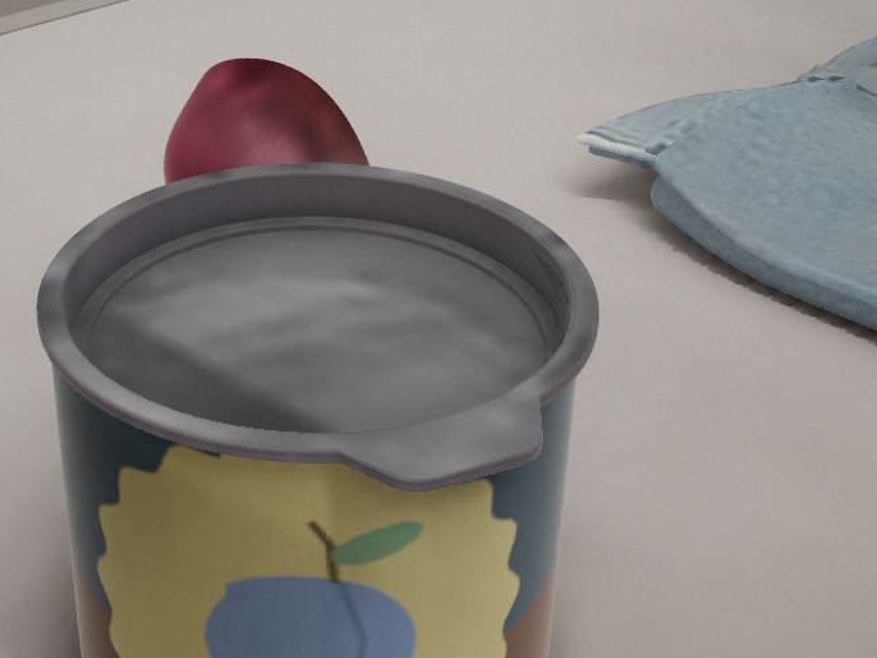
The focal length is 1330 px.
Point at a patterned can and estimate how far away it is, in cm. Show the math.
Location: (210, 348)
Edges: (56, 413), (572, 413)
Size in the image = 572 - 56 = 516 px
Actual size ≈ 5.7 cm
Distance = focal length × actual size / size in the image = 1330 × 5.7 / 516 = 14.7 cm
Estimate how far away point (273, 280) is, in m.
0.175
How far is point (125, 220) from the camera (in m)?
0.176
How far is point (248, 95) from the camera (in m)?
0.254
